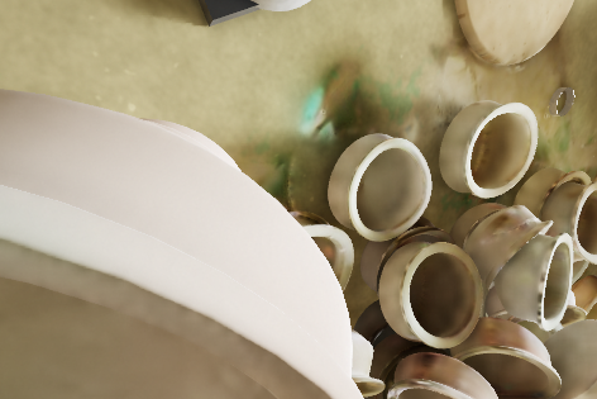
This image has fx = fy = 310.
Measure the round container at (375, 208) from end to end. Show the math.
Actual span ~ 12.3 cm
Edges: (354, 230), (407, 140)
Apparent span = sqrt((407 - 354)**2 + (230 - 140)**2) = 104 px
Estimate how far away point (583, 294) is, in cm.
73.5
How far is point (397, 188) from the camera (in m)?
0.447
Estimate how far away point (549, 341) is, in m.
0.484
